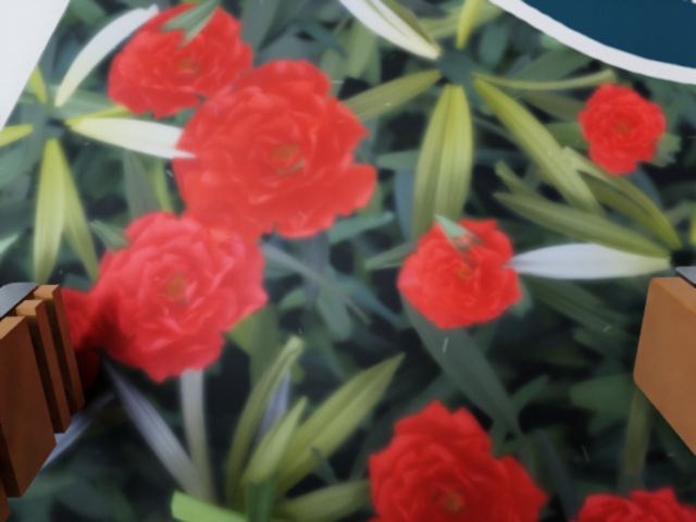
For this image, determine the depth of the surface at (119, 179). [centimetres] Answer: 8.2 centimetres
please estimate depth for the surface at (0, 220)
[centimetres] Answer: 8.2 centimetres
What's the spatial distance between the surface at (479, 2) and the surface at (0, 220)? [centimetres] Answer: 7.3 centimetres
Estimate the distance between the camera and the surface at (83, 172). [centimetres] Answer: 8.3 centimetres
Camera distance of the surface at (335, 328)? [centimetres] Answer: 7.8 centimetres
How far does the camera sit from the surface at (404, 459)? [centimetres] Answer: 7.6 centimetres
